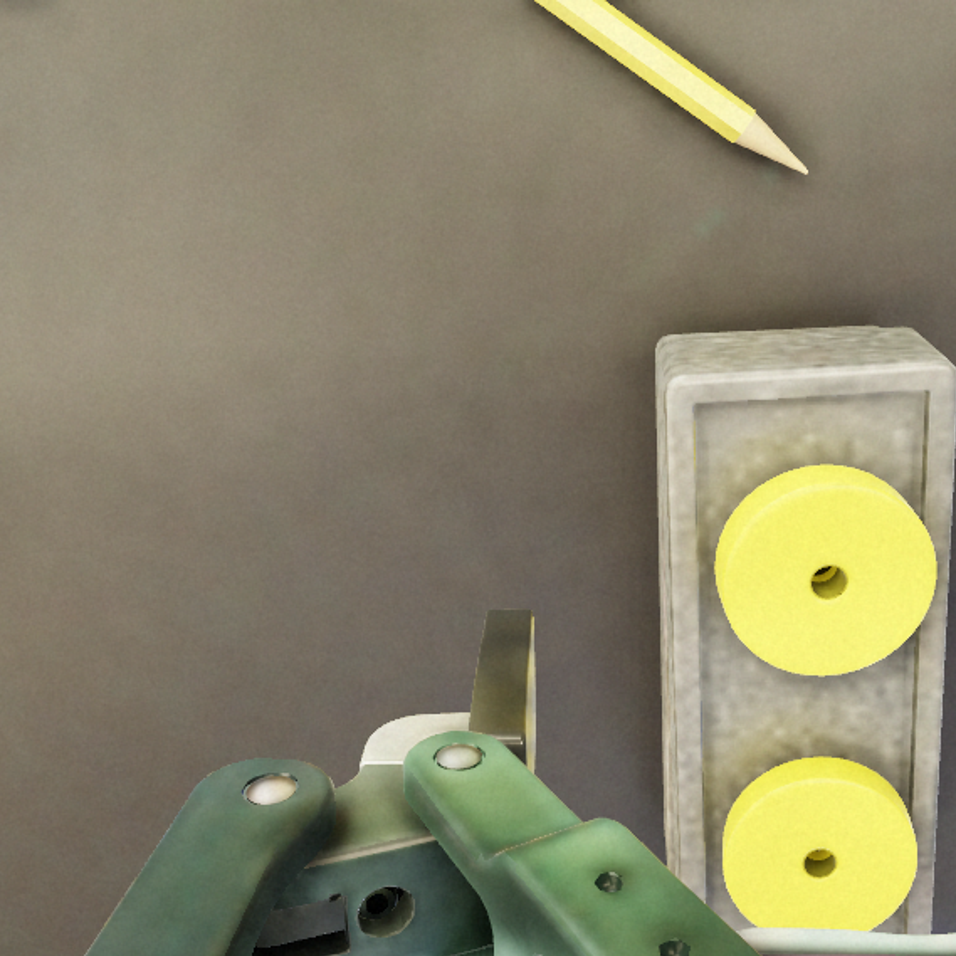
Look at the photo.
gripper centering move for the yellow disc located at x=866, y=824 (centimetres; positive means right and up) ... [2.5, -4.6]
vertical error from the gripper axis to the yellow pencil, wrist view (centimetres; count up as positive) ... 7.4
fingertip plane to the yellow pencil (centimetres) ... 8.3
fingertips to the yellow disc located at x=866, y=824 along approach axis (centimetres) ... 2.4
